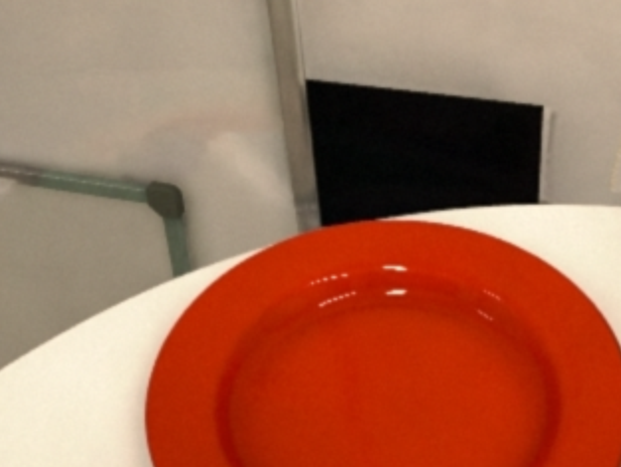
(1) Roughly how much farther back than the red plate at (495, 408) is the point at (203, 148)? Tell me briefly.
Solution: About 0.392m further away.
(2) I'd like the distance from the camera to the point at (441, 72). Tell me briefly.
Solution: Somewhere near 0.761m.
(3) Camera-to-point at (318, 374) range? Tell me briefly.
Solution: Roughly 0.545m.
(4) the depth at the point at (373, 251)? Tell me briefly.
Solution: 0.597m, roughly.
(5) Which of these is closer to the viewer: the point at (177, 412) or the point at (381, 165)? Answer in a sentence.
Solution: The point at (177, 412) is in front.
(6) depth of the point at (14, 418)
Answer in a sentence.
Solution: The camera is 0.562m from the point at (14, 418).
